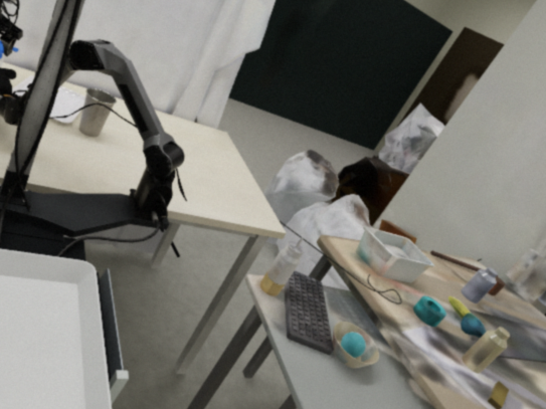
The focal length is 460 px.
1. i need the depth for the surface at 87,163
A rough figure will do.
Roughly 49 inches.
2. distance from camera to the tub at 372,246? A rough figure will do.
The depth is 63 inches.
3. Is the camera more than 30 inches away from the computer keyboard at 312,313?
yes
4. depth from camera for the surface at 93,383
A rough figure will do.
About 26 inches.
